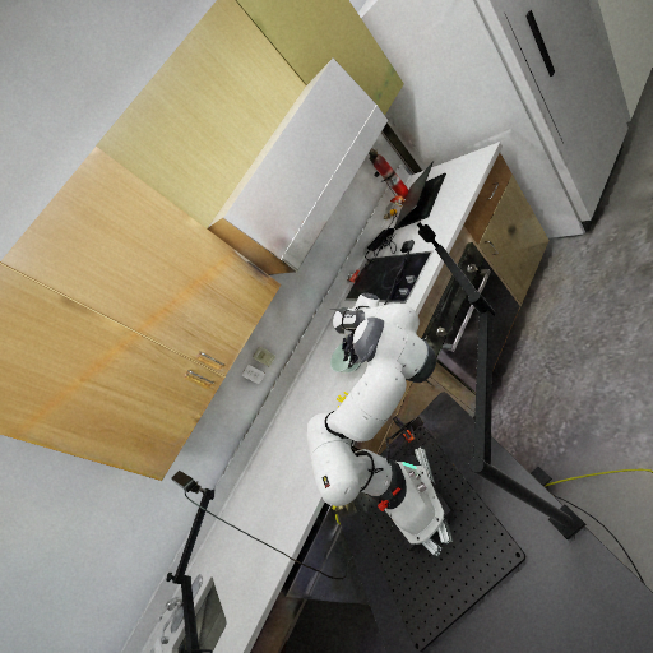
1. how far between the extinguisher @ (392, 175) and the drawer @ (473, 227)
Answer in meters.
0.62
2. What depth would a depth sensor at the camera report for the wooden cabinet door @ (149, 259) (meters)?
1.15
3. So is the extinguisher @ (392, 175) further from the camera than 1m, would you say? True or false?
true
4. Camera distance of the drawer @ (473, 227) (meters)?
1.67
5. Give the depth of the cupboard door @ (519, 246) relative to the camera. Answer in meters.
1.91
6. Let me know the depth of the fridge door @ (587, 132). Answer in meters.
1.82
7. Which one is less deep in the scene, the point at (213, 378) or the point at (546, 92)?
point at (213, 378)
